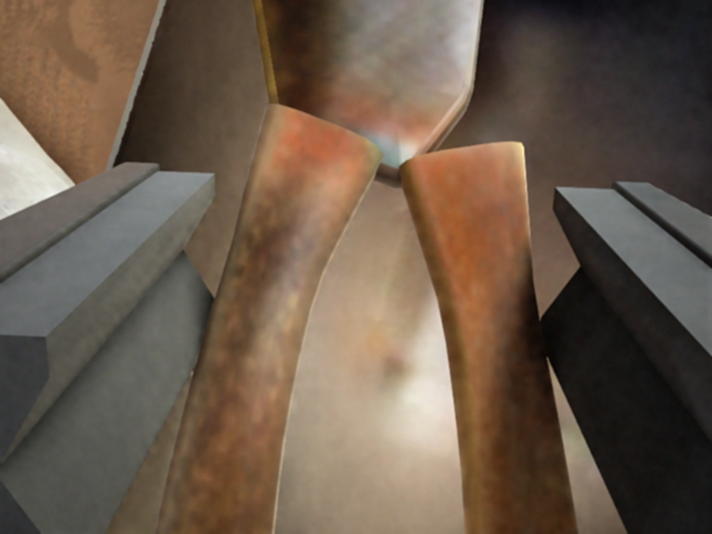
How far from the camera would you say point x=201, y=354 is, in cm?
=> 10.0 centimeters, roughly.
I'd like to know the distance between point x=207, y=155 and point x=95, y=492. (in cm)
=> About 13.0 centimeters, straight-line.
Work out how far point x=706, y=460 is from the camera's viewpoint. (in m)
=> 0.064 meters.
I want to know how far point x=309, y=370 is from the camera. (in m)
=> Its depth is about 0.232 meters.
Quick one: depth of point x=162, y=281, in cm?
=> 9.8 centimeters or so.
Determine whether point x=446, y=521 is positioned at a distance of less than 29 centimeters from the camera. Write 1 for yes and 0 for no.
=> 1
